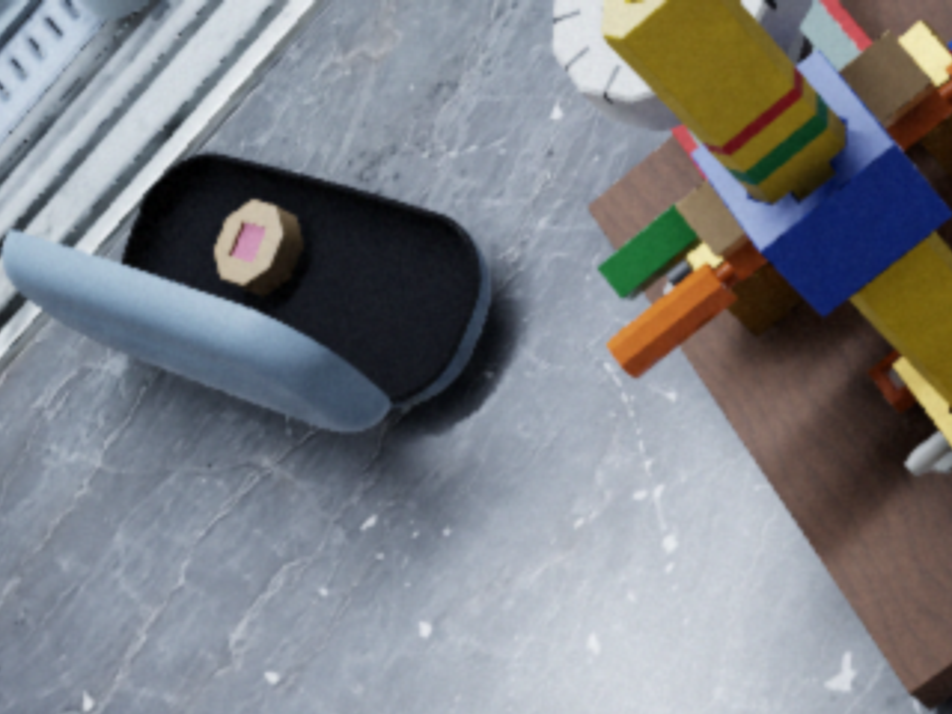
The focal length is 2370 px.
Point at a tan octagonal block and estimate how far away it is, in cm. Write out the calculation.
Pixel: (254, 230)
Edge pixels: (242, 288), (275, 205)
Apparent span = √((275 - 242)² + (288 - 205)²) = 89 px
Actual span ≈ 3.1 cm
Distance from the camera = focal length · actual span / apparent span = 2370 · 3.1 / 89 = 82.6 cm
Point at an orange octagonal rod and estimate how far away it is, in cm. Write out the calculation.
Pixel: (635, 349)
Edge pixels: (618, 362), (733, 270)
Apparent span = √((733 - 618)² + (362 - 270)²) = 147 px
Actual span ≈ 3.8 cm
Distance from the camera = focal length · actual span / apparent span = 2370 · 3.8 / 147 = 61.3 cm
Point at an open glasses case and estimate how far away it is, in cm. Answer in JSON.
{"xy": [367, 272], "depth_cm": 80.5}
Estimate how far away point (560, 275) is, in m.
0.76
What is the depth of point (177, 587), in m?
0.81
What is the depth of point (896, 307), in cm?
55.9
